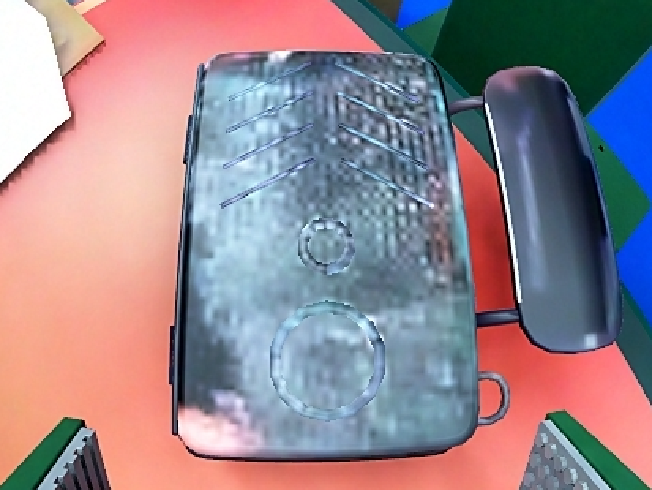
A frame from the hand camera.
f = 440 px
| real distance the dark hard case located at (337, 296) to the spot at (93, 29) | 19 centimetres |
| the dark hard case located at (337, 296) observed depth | 11 centimetres |
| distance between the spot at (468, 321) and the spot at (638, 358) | 12 centimetres |
